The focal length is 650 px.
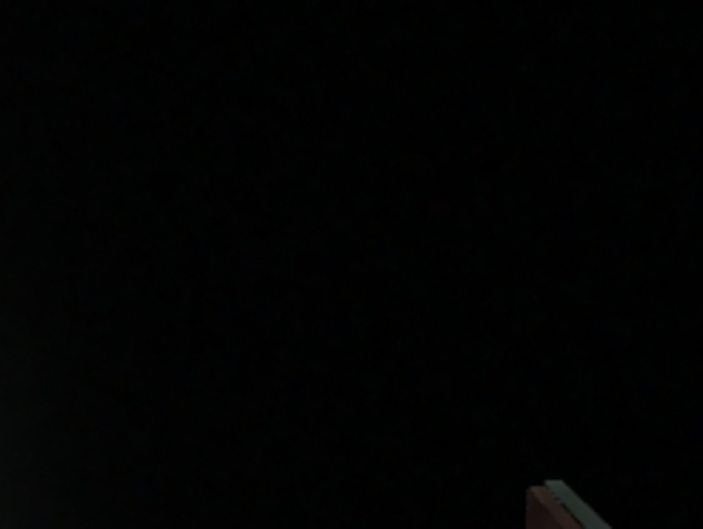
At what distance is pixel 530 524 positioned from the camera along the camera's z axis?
0.397 feet

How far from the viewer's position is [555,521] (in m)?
0.112

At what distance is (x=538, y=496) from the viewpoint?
11.8 cm

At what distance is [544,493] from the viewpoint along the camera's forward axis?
0.120 m

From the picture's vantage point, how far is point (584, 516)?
112mm

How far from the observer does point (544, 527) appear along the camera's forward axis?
116mm
